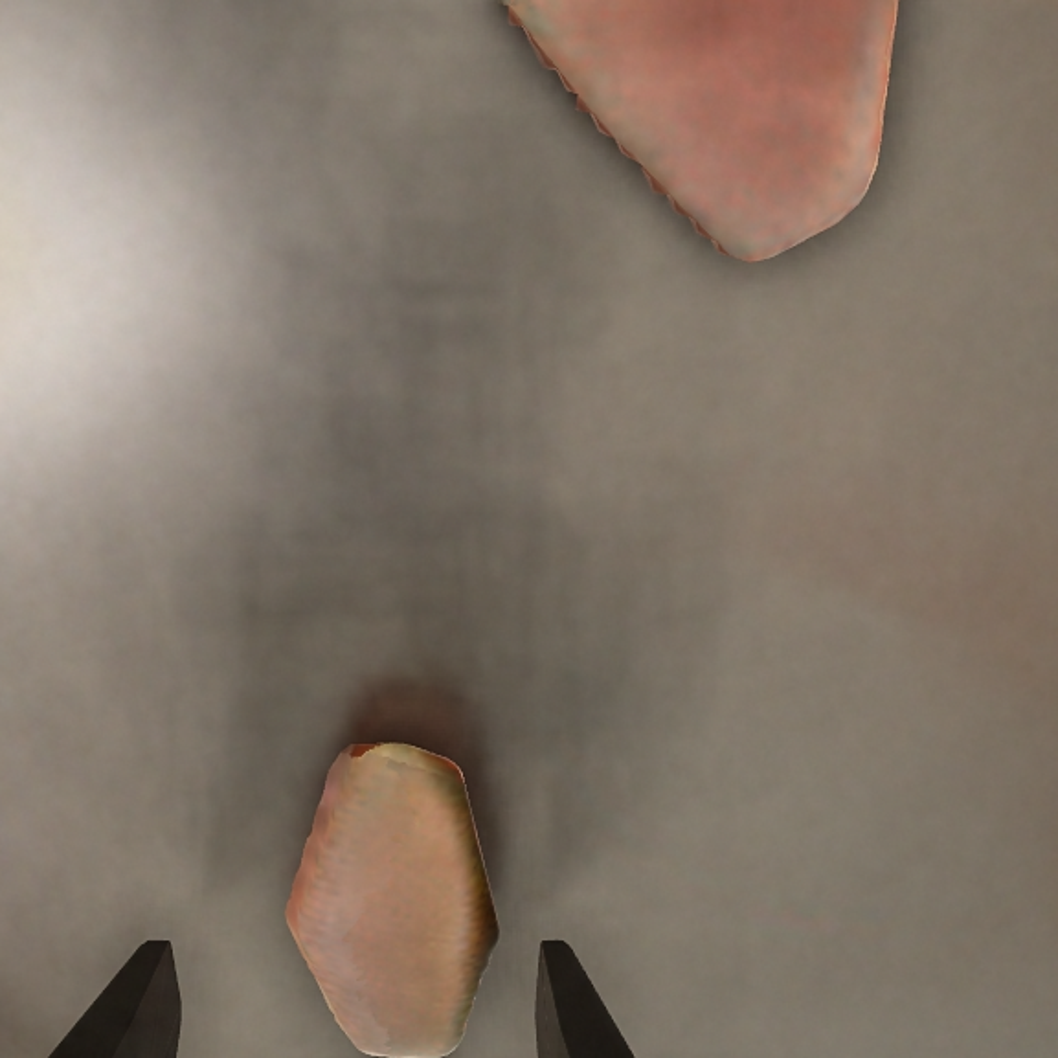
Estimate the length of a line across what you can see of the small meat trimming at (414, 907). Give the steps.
Real size ≈ 2.7 cm
Opposite edges: (297, 870), (499, 935)
Size in the image = √((499 − 297)² + (935 − 870)²) = 212 px
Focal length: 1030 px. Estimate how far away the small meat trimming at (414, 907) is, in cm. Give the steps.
Distance = focal length × real size / size in the image = 1030 × 2.7 / 212 = 13.1 cm
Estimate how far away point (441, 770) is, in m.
0.12
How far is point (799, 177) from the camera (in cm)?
8.8
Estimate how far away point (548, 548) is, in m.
0.11
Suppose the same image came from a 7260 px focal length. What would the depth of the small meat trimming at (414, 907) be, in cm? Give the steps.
Distance = focal length × real size / size in the image = 7260 × 2.7 / 212 = 92.5 cm
